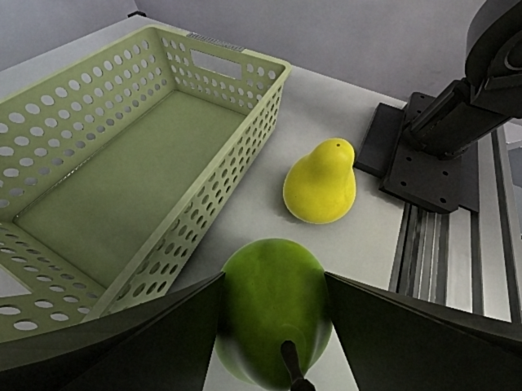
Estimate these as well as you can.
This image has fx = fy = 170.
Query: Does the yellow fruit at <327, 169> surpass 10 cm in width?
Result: no
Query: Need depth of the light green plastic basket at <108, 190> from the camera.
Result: 19.8 cm
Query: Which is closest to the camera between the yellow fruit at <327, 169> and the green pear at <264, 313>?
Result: the green pear
